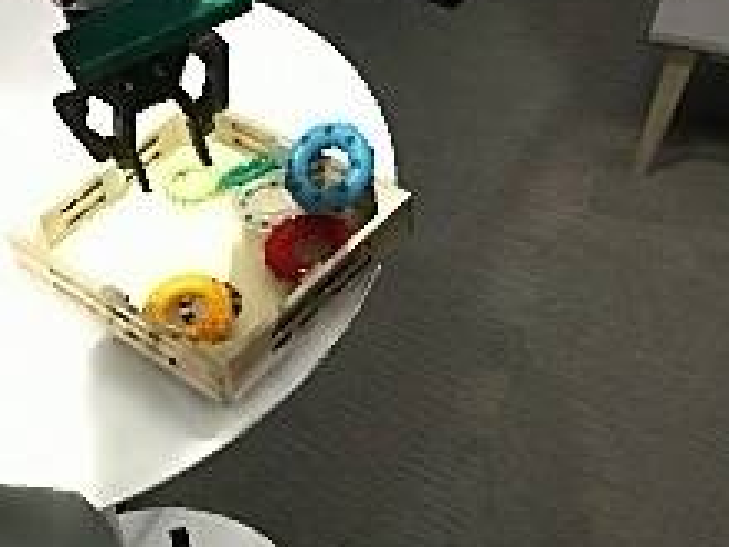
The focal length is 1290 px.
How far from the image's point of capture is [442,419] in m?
2.482

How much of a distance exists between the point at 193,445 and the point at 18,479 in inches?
6.18

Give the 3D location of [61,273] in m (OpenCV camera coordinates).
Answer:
(-0.296, 0.001, 1.233)

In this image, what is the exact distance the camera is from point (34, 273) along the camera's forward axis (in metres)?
1.278

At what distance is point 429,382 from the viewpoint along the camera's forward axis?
2543 mm

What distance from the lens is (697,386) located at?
250.9 centimetres

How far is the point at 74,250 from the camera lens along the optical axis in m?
1.317

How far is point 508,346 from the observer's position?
102.23 inches

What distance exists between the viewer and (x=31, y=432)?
1.160 meters

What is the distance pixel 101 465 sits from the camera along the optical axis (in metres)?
1.132

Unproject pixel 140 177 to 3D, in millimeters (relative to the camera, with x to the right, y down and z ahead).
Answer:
(-175, -74, 988)
